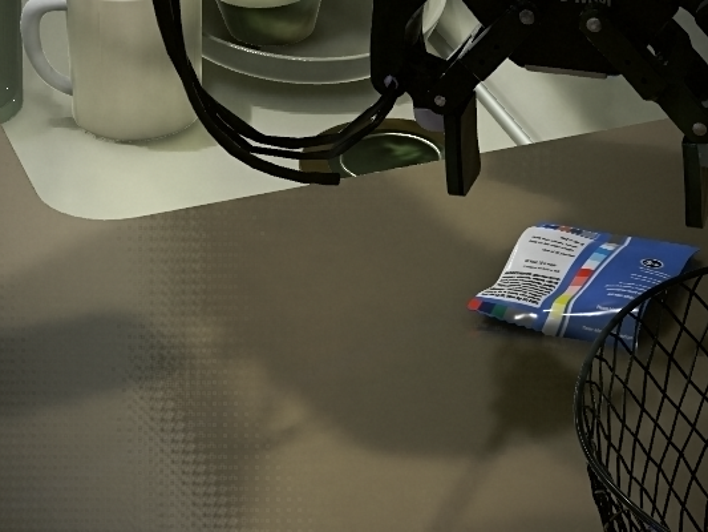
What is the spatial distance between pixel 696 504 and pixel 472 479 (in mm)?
82

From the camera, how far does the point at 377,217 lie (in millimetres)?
1166

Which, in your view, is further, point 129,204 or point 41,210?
point 129,204

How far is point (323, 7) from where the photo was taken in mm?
1832

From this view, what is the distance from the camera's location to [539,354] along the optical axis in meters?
1.074

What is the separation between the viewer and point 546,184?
1.189 metres

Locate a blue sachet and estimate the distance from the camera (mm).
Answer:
[555, 289], 1102 mm

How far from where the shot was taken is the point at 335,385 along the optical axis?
1057 mm

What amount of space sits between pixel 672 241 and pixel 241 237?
18.0 centimetres

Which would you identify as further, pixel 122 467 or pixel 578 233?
pixel 578 233

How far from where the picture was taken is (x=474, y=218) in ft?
3.819

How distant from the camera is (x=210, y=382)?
3.478 feet

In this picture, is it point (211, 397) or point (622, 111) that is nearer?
point (211, 397)

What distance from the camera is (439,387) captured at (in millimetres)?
1055

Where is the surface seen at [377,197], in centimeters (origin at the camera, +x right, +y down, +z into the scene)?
(1.0, -2.9, 118.1)

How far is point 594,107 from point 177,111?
0.874 feet

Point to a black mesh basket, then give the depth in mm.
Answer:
[594,464], 824 mm

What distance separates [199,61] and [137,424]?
68.1cm

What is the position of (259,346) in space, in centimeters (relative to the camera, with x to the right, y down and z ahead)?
(-3.7, 3.2, 108.1)
